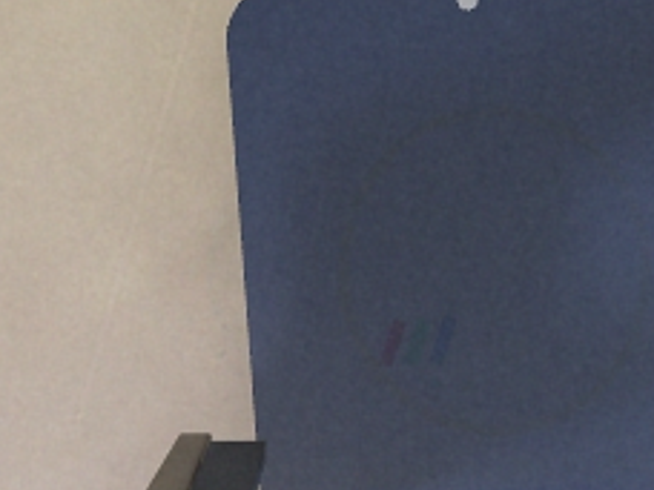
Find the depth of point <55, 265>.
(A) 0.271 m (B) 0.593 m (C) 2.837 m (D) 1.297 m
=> A
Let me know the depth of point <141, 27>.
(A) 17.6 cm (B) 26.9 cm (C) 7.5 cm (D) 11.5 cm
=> B
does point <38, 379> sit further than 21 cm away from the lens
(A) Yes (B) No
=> A
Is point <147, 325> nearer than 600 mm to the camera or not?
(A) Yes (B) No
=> A
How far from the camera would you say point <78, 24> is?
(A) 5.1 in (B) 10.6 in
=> B
